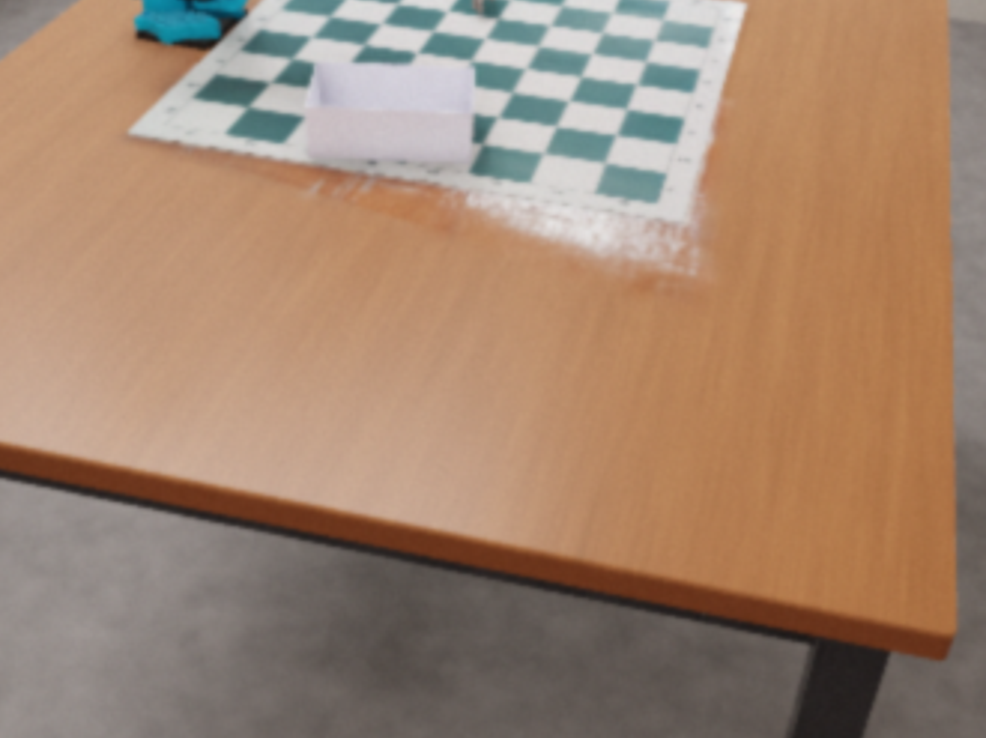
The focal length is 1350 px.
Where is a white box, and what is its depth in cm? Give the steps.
Pixel: (374, 118)
Edges: (305, 109), (471, 115)
Apparent size = √((471 - 305)² + (115 - 109)²) = 166 px
Actual size ≈ 14.4 cm
Distance from the camera = focal length × actual size / apparent size = 1350 × 14.4 / 166 = 117.1 cm
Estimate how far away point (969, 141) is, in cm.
292.5
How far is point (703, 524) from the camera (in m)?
0.86
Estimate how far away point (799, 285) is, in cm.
108.3
